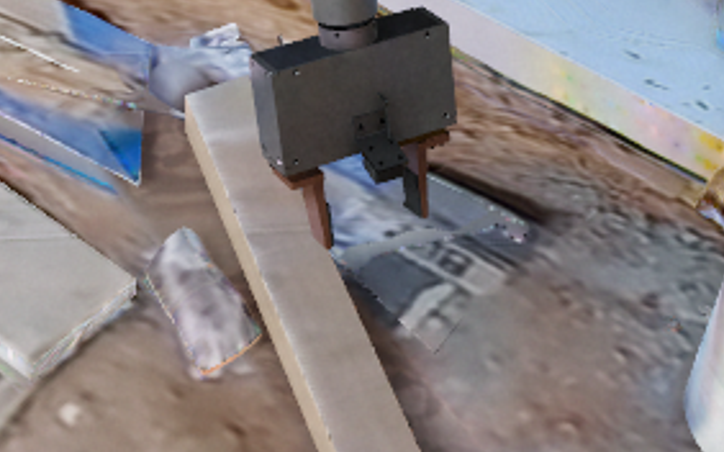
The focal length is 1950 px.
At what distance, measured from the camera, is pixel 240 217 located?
163.8 centimetres

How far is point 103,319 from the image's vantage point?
1.581 m

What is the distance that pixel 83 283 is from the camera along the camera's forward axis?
1.584 metres

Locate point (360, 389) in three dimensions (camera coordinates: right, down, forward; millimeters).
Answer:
(-1, 127, 1518)

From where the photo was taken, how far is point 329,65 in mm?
1402

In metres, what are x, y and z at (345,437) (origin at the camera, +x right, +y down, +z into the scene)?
(-0.013, 0.161, 1.485)

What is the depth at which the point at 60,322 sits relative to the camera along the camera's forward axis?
1555 mm

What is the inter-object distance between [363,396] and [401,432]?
45 millimetres

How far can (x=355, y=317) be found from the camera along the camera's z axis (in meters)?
1.569

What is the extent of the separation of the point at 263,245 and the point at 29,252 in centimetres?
19.1

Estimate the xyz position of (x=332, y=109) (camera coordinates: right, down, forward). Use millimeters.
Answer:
(-21, -85, 1417)

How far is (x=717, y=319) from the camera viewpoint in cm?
149.2

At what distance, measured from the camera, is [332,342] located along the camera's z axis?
1549 mm

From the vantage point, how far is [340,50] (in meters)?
1.408
